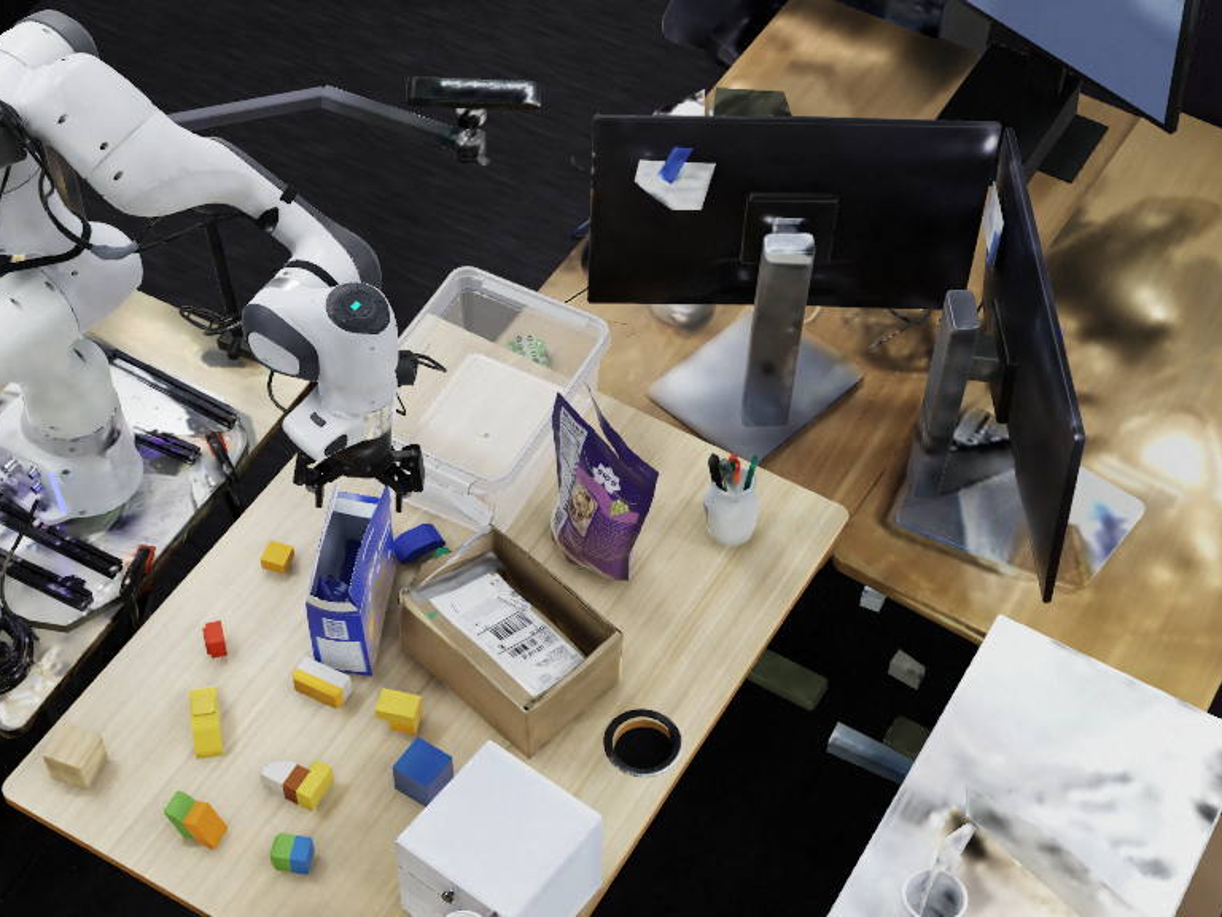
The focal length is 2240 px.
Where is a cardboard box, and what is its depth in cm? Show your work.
Pixel: (463, 632)
Opposite edges: (424, 562), (588, 707)
Apparent size = √((588 - 424)² + (707 - 562)²) = 219 px
True size ≈ 26.6 cm
Distance = focal length · true size / apparent size = 2240 · 26.6 / 219 = 272.1 cm
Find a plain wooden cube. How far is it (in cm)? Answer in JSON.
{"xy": [77, 758], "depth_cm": 261.2}
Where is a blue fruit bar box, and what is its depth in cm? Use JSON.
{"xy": [338, 636], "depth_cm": 268.4}
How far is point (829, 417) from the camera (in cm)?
321.3
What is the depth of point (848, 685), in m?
3.788
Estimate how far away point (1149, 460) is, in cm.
314.1
